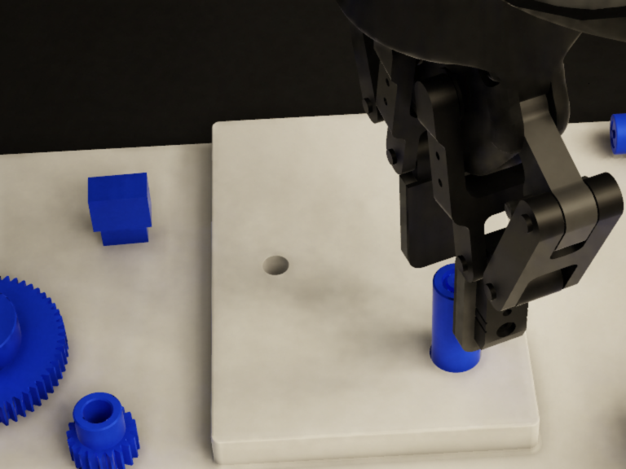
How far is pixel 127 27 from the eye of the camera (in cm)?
73.1

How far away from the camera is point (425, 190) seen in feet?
1.77

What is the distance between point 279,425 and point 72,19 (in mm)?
250

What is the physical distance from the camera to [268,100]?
27.41 inches

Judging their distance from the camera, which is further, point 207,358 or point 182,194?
point 182,194

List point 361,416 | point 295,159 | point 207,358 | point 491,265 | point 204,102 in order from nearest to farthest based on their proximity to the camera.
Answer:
point 491,265, point 361,416, point 207,358, point 295,159, point 204,102

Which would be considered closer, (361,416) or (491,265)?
(491,265)

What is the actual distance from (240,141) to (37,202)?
0.08m

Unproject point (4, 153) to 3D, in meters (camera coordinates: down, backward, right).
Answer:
(-0.032, -0.681, -0.120)

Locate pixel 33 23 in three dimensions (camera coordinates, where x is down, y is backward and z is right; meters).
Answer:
(-0.089, -0.735, -0.118)

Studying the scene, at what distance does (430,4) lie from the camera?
0.42 meters

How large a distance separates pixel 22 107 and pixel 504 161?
29.0 cm

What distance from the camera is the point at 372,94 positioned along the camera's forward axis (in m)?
0.54

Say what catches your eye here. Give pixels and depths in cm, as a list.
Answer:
- blue block (132, 216): 62.2 cm

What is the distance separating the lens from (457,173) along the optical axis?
477mm

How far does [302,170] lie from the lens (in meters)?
0.64

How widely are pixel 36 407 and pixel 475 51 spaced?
0.23 m

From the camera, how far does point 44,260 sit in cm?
63.1
